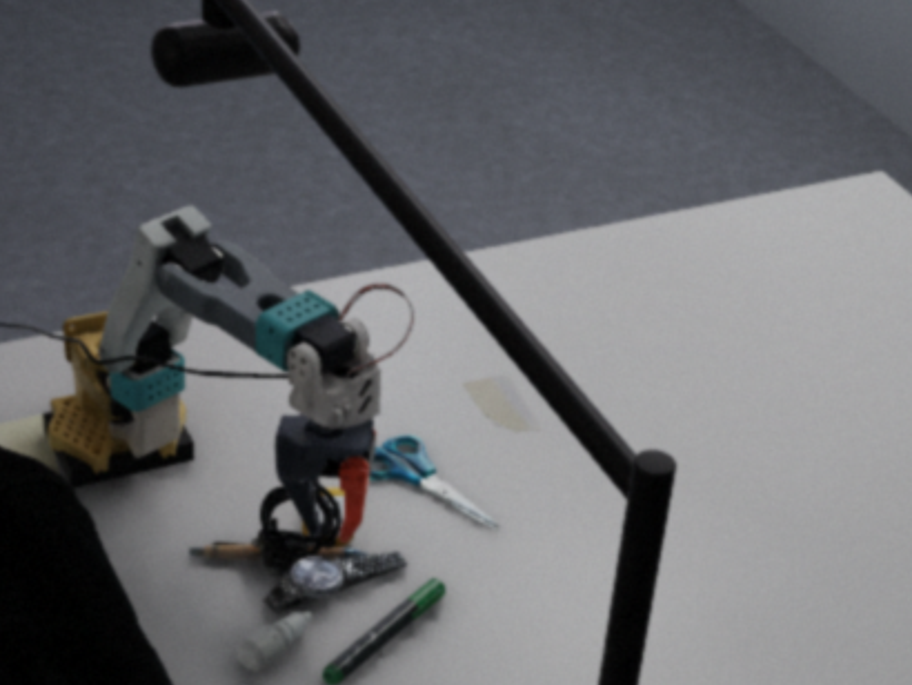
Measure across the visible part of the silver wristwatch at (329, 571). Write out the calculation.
True size ~ 9.4 cm
Endpoints: (267, 595), (378, 553)
Size in the image = sqrt((378 - 267)**2 + (595 - 553)**2) = 119 px
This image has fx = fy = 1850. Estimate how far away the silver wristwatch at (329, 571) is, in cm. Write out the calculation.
Distance from the camera = focal length * true size / size in the image = 1850 * 9.4 / 119 = 146.1 cm
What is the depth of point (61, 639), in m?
1.283
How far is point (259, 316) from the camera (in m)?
1.241
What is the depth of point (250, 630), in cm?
135.1
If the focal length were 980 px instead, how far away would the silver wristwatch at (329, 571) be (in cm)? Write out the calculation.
Distance from the camera = focal length * true size / size in the image = 980 * 9.4 / 119 = 77.4 cm
